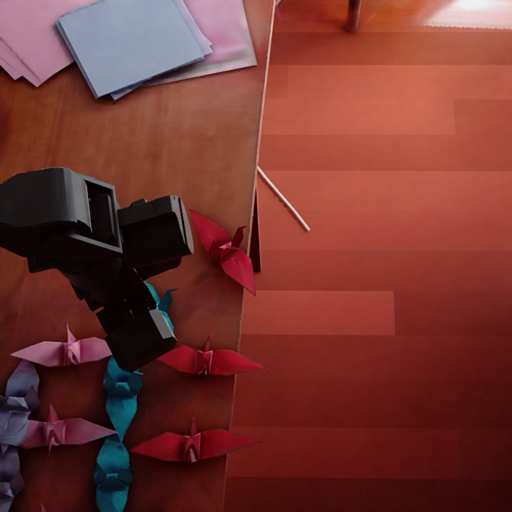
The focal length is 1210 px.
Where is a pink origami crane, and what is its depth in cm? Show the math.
Pixel: (89, 345)
Edge pixels: (9, 355), (98, 338)
Apparent size = √((98 - 9)² + (355 - 338)²) = 91 px
Actual size ≈ 9.9 cm
Distance from the camera = focal length × actual size / apparent size = 1210 × 9.9 / 91 = 131.6 cm
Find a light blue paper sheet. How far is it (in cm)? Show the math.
Pixel: (149, 50)
Edge pixels: (78, 57), (181, 18)
Apparent size = √((181 - 78)² + (57 - 18)²) = 110 px
Actual size ≈ 14.7 cm
Distance from the camera = focal length × actual size / apparent size = 1210 × 14.7 / 110 = 161.7 cm
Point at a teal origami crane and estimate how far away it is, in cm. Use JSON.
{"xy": [116, 382], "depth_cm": 132.9}
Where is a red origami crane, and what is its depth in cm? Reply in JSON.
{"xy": [192, 443], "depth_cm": 126.9}
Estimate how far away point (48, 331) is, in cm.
137.6
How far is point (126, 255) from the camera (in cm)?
111.3
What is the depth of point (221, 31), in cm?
160.3
